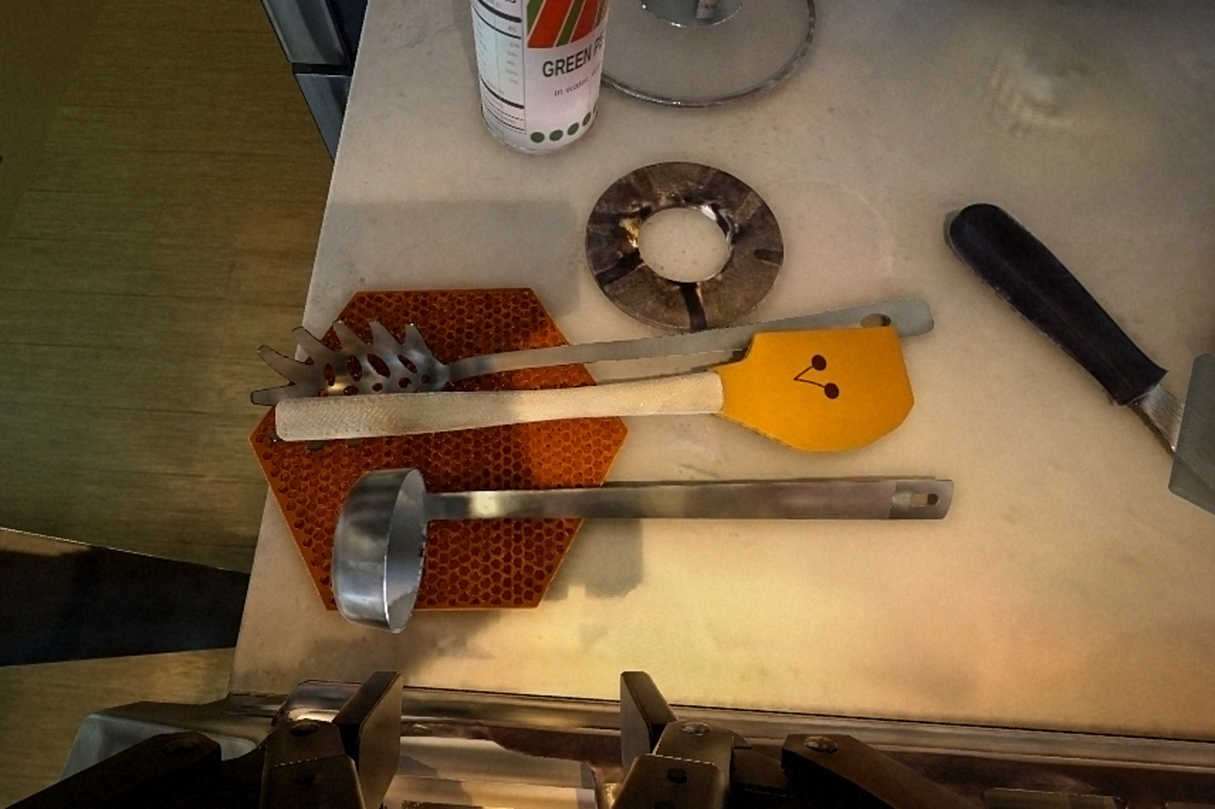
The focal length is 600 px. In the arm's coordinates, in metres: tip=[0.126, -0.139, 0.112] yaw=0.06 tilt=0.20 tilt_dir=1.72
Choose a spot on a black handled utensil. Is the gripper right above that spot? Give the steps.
Black handled utensil: pixel (987, 236)
Going straight down, the gripper lands at: (522, 667)
Offset right in the picture ≈ 0.252 m
Offset up in the picture ≈ 0.217 m
Picture right, in the arm's axes = (cos(yaw), sin(yaw)) = (cos(0.06), sin(0.06)) = (0.998, 0.060)
Picture up, in the arm's axes = (-sin(yaw), cos(yaw)) = (-0.060, 0.998)
Move = offset right × picture right + offset up × picture up = 0.252 × (0.998, 0.060) + 0.217 × (-0.060, 0.998) = (0.238, 0.232) m
New position = tip + move = (0.126, -0.139) + (0.238, 0.232) = (0.364, 0.093) m
Length of the move = √(0.238² + 0.232²) = 0.332 m
Lined up (within 0.02 m)? 0.332 ≥ 0.02, so no
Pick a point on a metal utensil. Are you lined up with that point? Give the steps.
Metal utensil: pixel (381, 588)
Going straight down, the gripper lands at: (522, 667)
Offset right in the picture ≈ -0.050 m
Offset up in the picture ≈ 0.032 m
Picture right, in the arm's axes = (cos(yaw), sin(yaw)) = (cos(0.06), sin(0.06)) = (0.998, 0.060)
Picture up, in the arm's axes = (-sin(yaw), cos(yaw)) = (-0.060, 0.998)
Move = offset right × picture right + offset up × picture up = -0.050 × (0.998, 0.060) + 0.032 × (-0.060, 0.998) = (-0.052, 0.029) m
New position = tip + move = (0.126, -0.139) + (-0.052, 0.029) = (0.074, -0.110) m
Length of the move = √((-0.052)² + 0.029²) = 0.060 m
Lined up (within 0.02 m)? 0.060 ≥ 0.02, so no
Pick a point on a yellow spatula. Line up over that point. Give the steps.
Yellow spatula: pixel (842, 396)
Going straight down, the gripper lands at: (522, 667)
Offset right in the picture ≈ 0.163 m
Offset up in the picture ≈ 0.128 m
Picture right, in the arm's axes = (cos(yaw), sin(yaw)) = (cos(0.06), sin(0.06)) = (0.998, 0.060)
Picture up, in the arm's axes = (-sin(yaw), cos(yaw)) = (-0.060, 0.998)
Move = offset right × picture right + offset up × picture up = 0.163 × (0.998, 0.060) + 0.128 × (-0.060, 0.998) = (0.155, 0.138) m
New position = tip + move = (0.126, -0.139) + (0.155, 0.138) = (0.281, -0.001) m
Length of the move = √(0.155² + 0.138²) = 0.208 m
Lined up before the move (within 0.02 m)? 0.208 ≥ 0.02, so no
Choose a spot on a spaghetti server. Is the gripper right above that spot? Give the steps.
Spaghetti server: pixel (903, 314)
Going straight down, the gripper lands at: (522, 667)
Offset right in the picture ≈ 0.206 m
Offset up in the picture ≈ 0.176 m
Picture right, in the arm's axes = (cos(yaw), sin(yaw)) = (cos(0.06), sin(0.06)) = (0.998, 0.060)
Picture up, in the arm's axes = (-sin(yaw), cos(yaw)) = (-0.060, 0.998)
Move = offset right × picture right + offset up × picture up = 0.206 × (0.998, 0.060) + 0.176 × (-0.060, 0.998) = (0.195, 0.188) m
New position = tip + move = (0.126, -0.139) + (0.195, 0.188) = (0.321, 0.049) m
Length of the move = √(0.195² + 0.188²) = 0.271 m
Lined up (within 0.02 m)? 0.271 ≥ 0.02, so no
